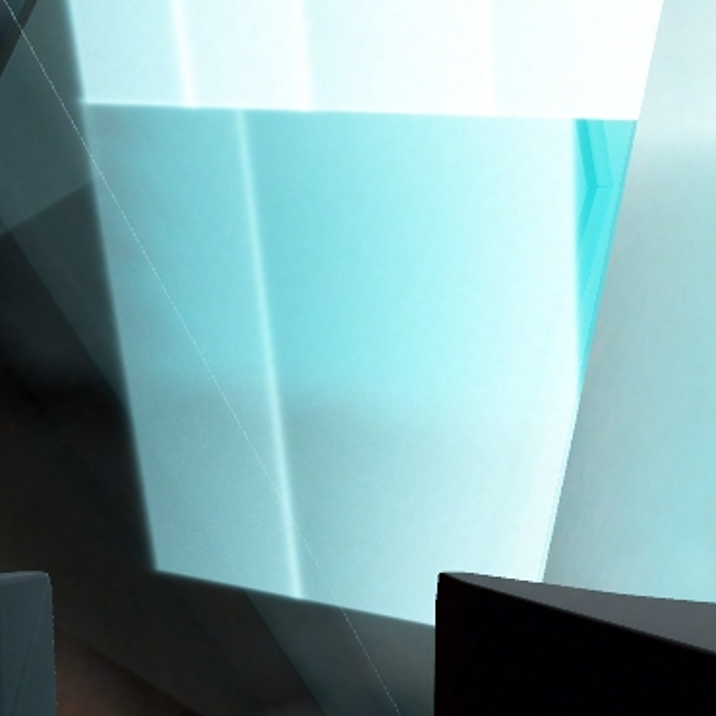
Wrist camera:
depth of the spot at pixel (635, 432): 27 in
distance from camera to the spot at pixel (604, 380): 23 in
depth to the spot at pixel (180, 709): 10 in
